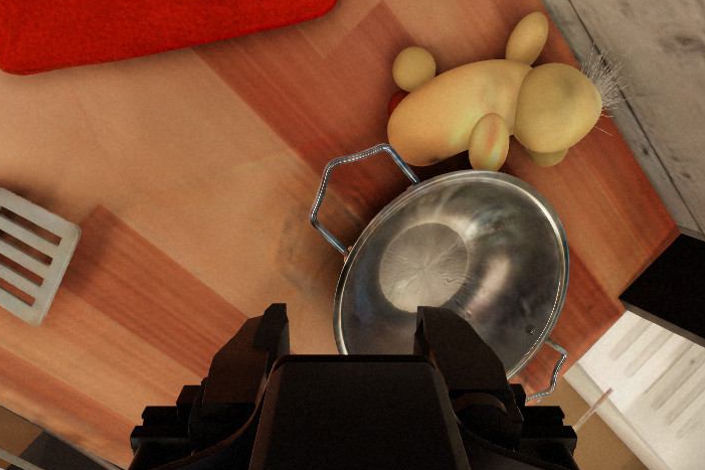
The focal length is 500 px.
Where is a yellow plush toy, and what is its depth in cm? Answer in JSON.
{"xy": [467, 113], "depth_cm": 17.2}
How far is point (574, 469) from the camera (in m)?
0.100
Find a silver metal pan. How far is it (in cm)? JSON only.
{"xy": [493, 253], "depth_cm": 21.1}
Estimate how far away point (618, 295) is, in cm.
24.7
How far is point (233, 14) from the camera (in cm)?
14.9
